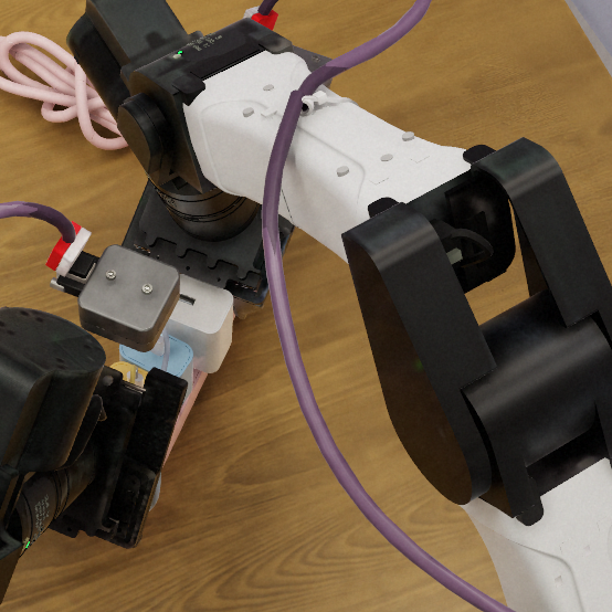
Q1. Looking at this photo, what's the depth of pixel (482, 82) (millimeters)?
A1. 1232

Q2. Is pixel (267, 394) nearer than 2000 millimeters to the camera or not? Yes or no?
A2. yes

Q3. Which one is less deep in the scene, pixel (91, 125) or pixel (415, 462)?
A3. pixel (415, 462)

Q4. Which would the camera see as farther away: pixel (388, 139) or pixel (291, 13)?
A4. pixel (291, 13)

Q5. how far away is pixel (91, 125) from pixel (267, 394)
In millimeters, please.
A5. 220

Q6. How far from the camera would you say pixel (29, 498) is (millimeters)?
A6. 802

Q7. Estimate the true distance between pixel (388, 139) and pixel (415, 462). In millimeters, please.
A7. 140

